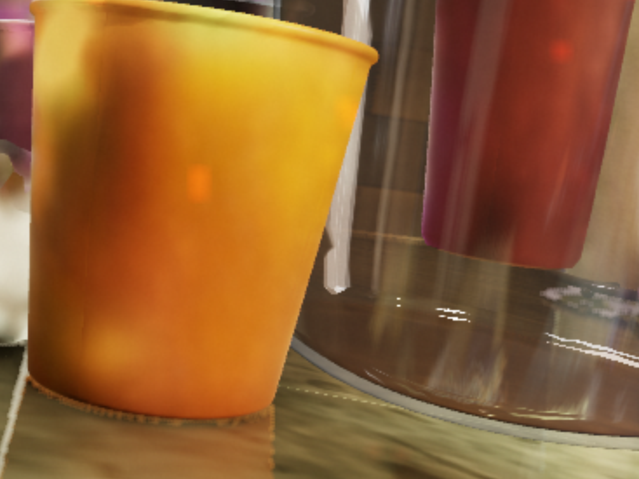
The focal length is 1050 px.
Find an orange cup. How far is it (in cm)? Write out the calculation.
Location: (145, 291)
Opposite edges: (152, 415), (207, 7)
Size in pixels = √((207 − 152)² + (415 − 7)²) = 412 px
True size ≈ 8.3 cm
Depth = focal length × true size / size in pixels = 1050 × 8.3 / 412 = 21.2 cm
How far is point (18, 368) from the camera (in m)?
0.242
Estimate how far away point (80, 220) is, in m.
0.215
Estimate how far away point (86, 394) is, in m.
0.218
